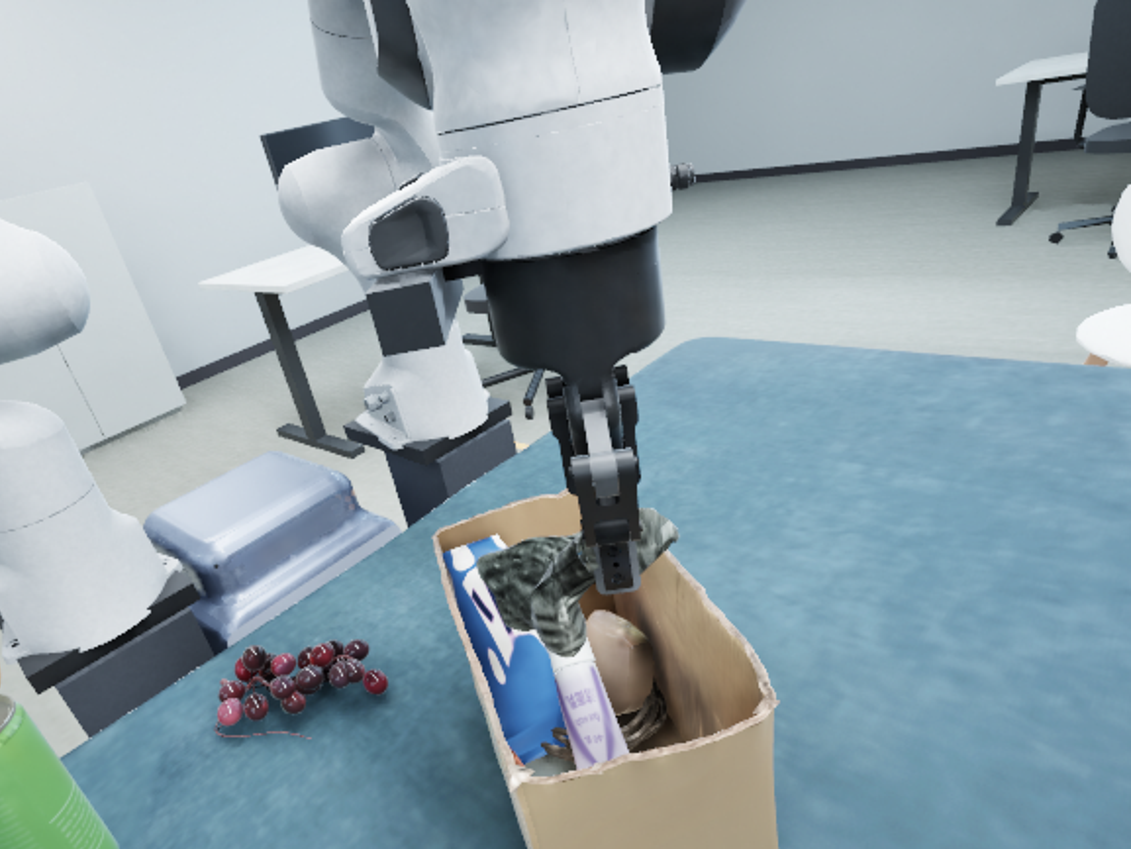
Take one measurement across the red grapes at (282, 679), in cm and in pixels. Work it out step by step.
Actual size ≈ 12.5 cm
Edge pixels: (219, 700), (368, 653)
Size in pixels = √((368 - 219)² + (700 - 653)²) = 156 px
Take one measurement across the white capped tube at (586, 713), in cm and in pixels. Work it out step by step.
Actual size ≈ 3.3 cm
Edge pixels: (564, 721), (611, 705)
Size in pixels = √((611 - 564)² + (721 - 705)²) = 50 px
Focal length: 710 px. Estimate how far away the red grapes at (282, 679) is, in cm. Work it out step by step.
Depth = focal length × actual size / size in pixels = 710 × 12.5 / 156 = 56.9 cm
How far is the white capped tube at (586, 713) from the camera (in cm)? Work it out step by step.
Depth = focal length × actual size / size in pixels = 710 × 3.3 / 50 = 46.9 cm
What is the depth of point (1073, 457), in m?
0.695
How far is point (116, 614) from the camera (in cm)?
72.7
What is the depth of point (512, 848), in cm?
45.4
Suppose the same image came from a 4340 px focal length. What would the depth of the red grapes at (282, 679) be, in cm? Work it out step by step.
Depth = focal length × actual size / size in pixels = 4340 × 12.5 / 156 = 347.8 cm
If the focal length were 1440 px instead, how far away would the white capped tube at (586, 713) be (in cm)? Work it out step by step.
Depth = focal length × actual size / size in pixels = 1440 × 3.3 / 50 = 95.0 cm
